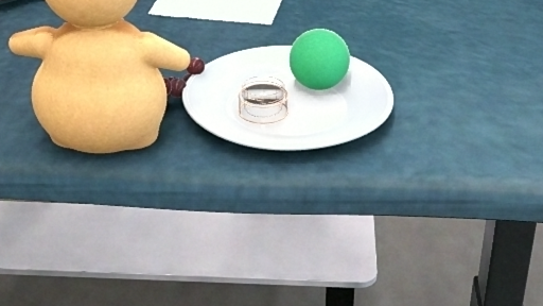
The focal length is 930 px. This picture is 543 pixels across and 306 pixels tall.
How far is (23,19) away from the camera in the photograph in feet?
3.569

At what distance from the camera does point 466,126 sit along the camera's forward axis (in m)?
0.880

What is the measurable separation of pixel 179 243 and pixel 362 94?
800mm

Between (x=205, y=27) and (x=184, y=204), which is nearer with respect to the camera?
(x=184, y=204)

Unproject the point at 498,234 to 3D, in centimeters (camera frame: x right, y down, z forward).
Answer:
(28.2, 10.0, 116.2)

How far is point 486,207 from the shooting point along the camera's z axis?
79.7 cm

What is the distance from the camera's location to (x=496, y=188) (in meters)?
0.793

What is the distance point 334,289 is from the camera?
1.601 meters

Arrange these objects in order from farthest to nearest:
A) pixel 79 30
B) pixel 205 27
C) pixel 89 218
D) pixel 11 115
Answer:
1. pixel 89 218
2. pixel 205 27
3. pixel 11 115
4. pixel 79 30

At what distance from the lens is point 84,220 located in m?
1.701

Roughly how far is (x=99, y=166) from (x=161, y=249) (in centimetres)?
82.4

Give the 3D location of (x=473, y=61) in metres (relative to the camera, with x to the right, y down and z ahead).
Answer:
(0.217, -0.098, 0.998)

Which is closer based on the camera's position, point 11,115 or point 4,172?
point 4,172

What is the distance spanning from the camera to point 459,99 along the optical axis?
3.038 ft

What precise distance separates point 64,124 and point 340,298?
2.957ft

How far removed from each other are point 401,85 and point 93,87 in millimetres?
326

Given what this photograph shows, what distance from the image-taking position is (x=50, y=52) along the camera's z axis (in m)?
0.796
